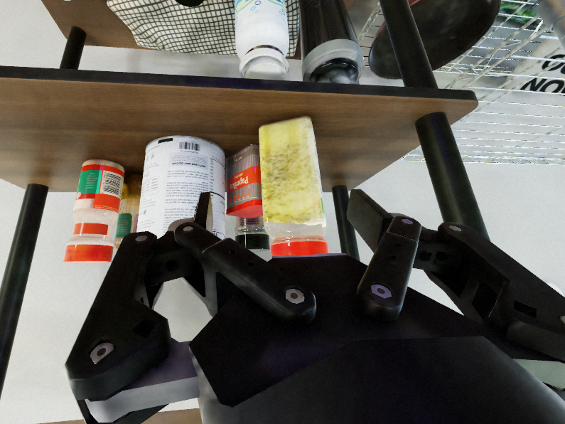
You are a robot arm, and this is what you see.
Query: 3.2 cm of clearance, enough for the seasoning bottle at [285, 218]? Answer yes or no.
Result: No
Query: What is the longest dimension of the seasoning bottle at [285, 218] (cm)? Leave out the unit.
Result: 12.3
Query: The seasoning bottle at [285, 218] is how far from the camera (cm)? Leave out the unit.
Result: 23.1
